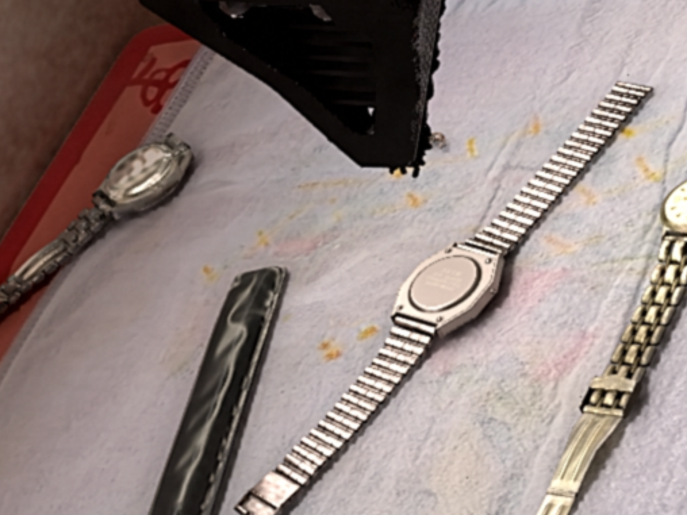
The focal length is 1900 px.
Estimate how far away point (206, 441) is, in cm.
64.5
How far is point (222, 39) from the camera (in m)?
0.413
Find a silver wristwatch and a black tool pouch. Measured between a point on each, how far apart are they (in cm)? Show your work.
Silver wristwatch: pixel (418, 307), depth ≈ 64.5 cm
Black tool pouch: pixel (252, 300), depth ≈ 69.1 cm
Gap in the image plane ≈ 5.5 cm
Depth gap = 69.1 - 64.5 = 4.6 cm
Total distance = √(gap in the image plane² + depth gap²) = √(5.5² + 4.6²) = 7.2 cm
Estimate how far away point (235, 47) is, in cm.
41.5
